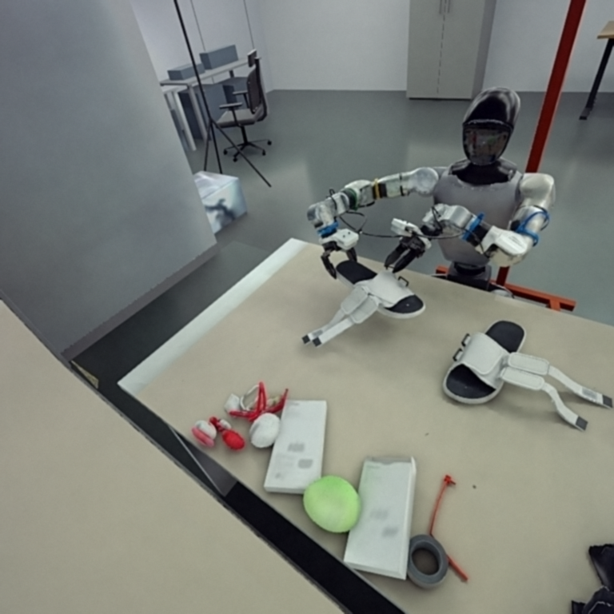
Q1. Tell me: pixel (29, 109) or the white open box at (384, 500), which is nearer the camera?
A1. the white open box at (384, 500)

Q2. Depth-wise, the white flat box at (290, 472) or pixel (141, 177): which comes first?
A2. the white flat box at (290, 472)

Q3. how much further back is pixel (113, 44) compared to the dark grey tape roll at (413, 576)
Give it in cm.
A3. 131.4 centimeters

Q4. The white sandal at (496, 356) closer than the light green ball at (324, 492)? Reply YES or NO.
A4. NO

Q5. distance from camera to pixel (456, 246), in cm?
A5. 108.9 centimeters

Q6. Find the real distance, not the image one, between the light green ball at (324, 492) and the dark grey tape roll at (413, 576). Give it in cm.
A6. 17.8 centimeters

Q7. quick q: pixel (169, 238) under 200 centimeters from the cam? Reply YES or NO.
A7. NO

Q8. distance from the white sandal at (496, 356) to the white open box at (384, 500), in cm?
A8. 40.1 centimeters

